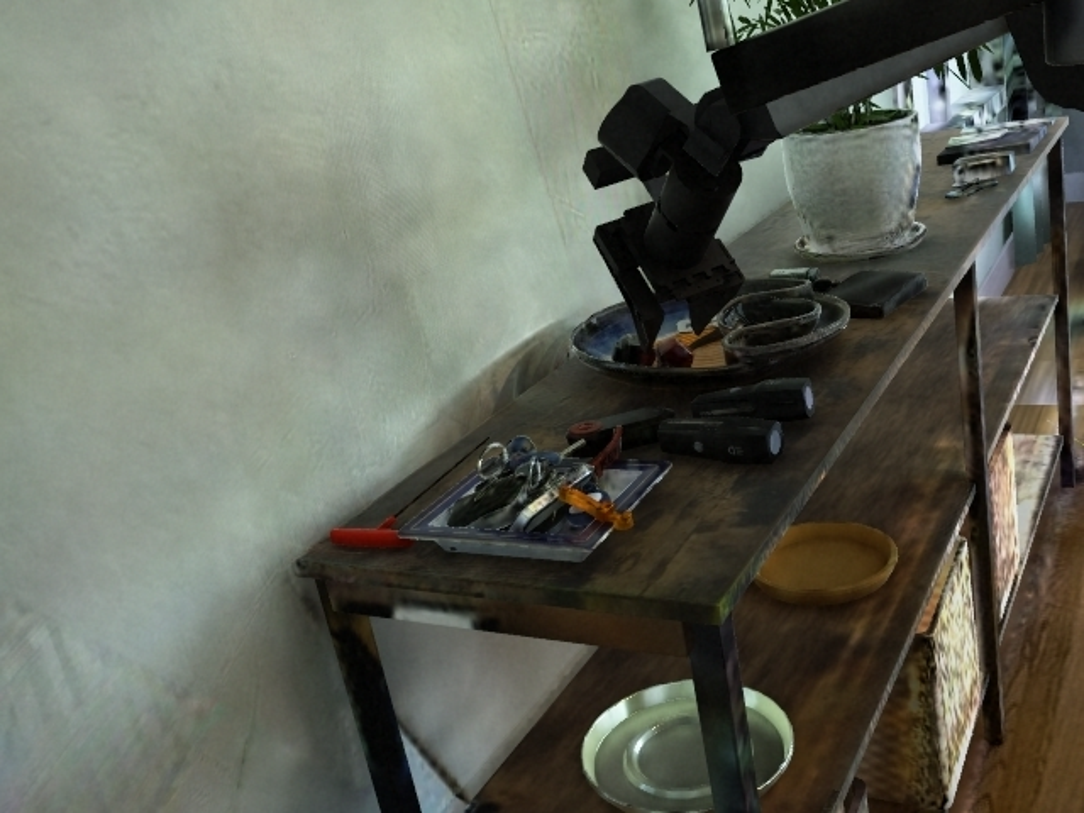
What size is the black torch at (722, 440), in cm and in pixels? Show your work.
True span ≈ 10.4 cm
Edge pixels: (659, 440), (784, 440)
Span in the image = 784 − 659 = 125 px
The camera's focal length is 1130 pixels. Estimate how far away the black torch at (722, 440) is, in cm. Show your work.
Distance from the camera = focal length × true span ÷ span in the image = 1130 × 10.4 ÷ 125 = 94.0 cm
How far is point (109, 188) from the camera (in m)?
0.754
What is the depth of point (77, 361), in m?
0.734
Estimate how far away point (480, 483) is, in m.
0.870
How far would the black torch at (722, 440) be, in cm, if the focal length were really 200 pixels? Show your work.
Distance from the camera = focal length × true span ÷ span in the image = 200 × 10.4 ÷ 125 = 16.6 cm
